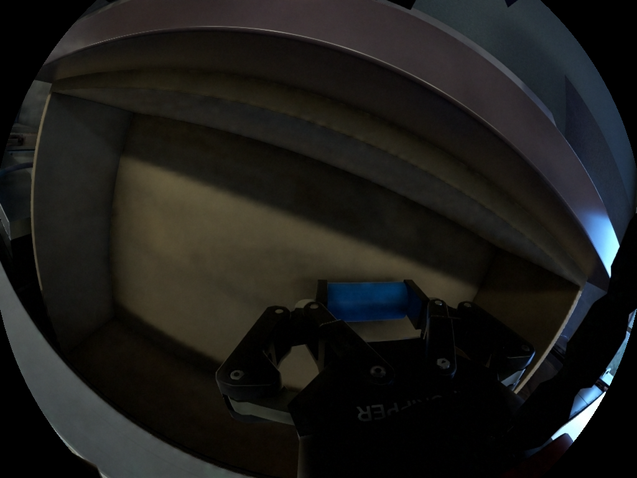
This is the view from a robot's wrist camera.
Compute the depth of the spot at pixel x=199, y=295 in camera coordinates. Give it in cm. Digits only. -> 18.7
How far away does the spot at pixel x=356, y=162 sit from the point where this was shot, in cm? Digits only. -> 10.4
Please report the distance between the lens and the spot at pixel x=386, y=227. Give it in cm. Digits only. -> 16.9
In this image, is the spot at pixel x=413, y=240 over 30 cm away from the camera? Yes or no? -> No
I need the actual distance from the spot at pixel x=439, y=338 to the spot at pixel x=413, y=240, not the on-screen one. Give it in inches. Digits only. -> 4.1
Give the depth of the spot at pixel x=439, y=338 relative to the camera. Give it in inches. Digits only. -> 3.1
